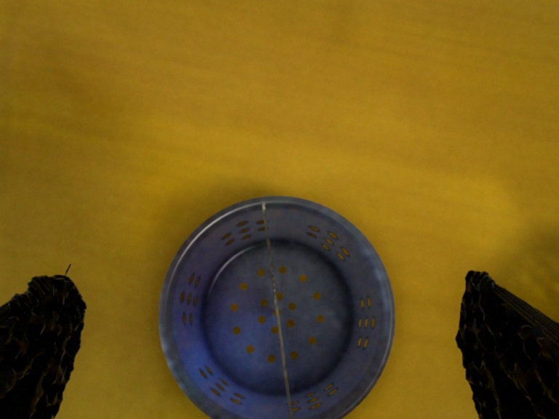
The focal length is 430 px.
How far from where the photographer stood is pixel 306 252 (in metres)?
0.18

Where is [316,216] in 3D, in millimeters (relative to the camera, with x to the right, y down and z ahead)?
(12, 2, 146)

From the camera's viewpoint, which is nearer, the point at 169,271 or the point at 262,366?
the point at 169,271

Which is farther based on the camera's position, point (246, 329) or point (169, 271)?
point (246, 329)

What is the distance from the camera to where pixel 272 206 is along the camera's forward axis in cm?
14.6

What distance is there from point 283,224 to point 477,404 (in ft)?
0.28

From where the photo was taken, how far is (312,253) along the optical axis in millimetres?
177

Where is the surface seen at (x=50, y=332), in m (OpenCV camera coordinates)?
(-0.050, 0.027, 0.095)

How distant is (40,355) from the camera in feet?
0.29

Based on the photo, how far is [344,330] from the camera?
0.17m

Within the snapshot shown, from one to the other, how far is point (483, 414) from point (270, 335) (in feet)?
0.29

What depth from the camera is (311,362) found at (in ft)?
0.54

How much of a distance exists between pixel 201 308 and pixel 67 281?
0.250 ft

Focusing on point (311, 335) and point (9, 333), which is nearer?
point (9, 333)

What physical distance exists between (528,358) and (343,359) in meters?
0.09

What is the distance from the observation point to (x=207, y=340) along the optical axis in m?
0.17

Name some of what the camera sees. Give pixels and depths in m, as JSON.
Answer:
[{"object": "wire handle", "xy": [264, 212], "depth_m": 0.144}]

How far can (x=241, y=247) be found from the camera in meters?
0.18
